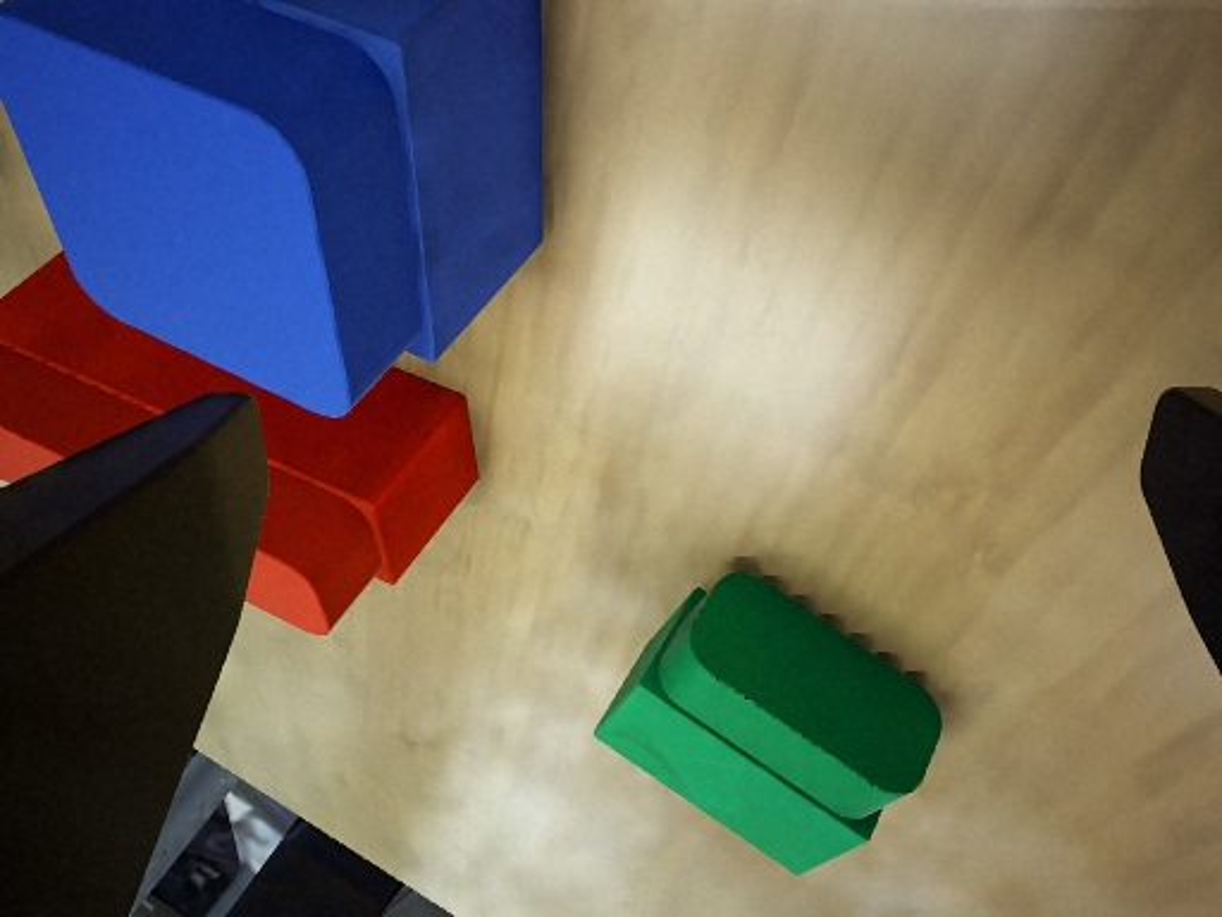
Input: I need the width of the green block located at (795, 684). I need it in millimeters. Say it as you would aloud.
Output: sixty-five millimetres
Input: How far does the camera sit from the green block located at (795, 684)? I need it in millimeters. Say it as you would aloud.
Output: two hundred sixty-two millimetres
